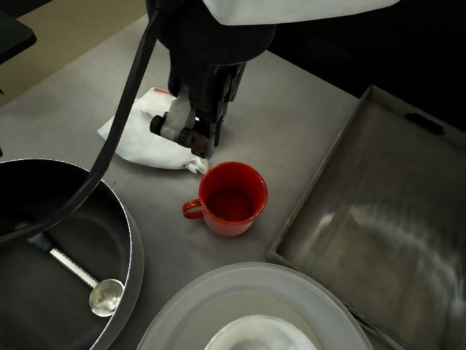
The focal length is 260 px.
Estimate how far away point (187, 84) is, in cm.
15.6
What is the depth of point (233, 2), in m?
0.06
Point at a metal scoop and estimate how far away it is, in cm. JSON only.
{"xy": [107, 298], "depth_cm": 33.8}
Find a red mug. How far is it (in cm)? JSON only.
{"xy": [220, 194], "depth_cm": 42.5}
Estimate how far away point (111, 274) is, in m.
0.35
